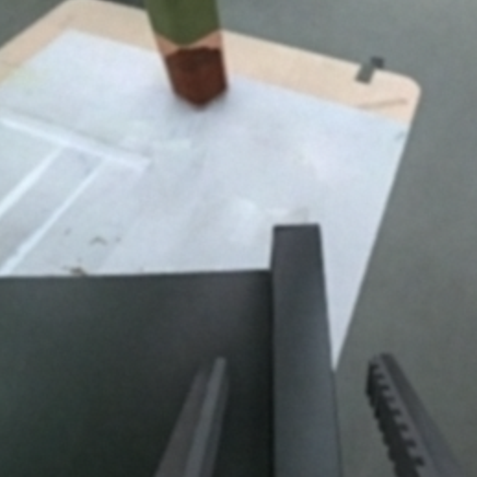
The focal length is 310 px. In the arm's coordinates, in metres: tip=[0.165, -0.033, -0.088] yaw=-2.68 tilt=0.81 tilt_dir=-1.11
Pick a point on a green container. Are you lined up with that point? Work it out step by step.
Green container: at (179, 15)
Going straight down, the gripper lands at: (295, 376)
Gap right in the picture ≈ -0.098 m
Gap up in the picture ≈ 0.320 m
Picture right, in the arm's axes = (cos(yaw), sin(yaw)) = (cos(-2.68), sin(-2.68)) = (-0.895, -0.445)
Picture up, in the arm's axes = (-sin(yaw), cos(yaw)) = (0.445, -0.895)
Move = gap right × picture right + gap up × picture up = -0.098 × (-0.895, -0.445) + 0.320 × (0.445, -0.895) = (0.230, -0.243) m
Goal = tip + move = (0.165, -0.033) + (0.230, -0.243) = (0.395, -0.276) m
Distance to move = √(0.230² + (-0.243)²) = 0.335 m
Lined up (within 0.02 m)? 0.335 ≥ 0.02, so no
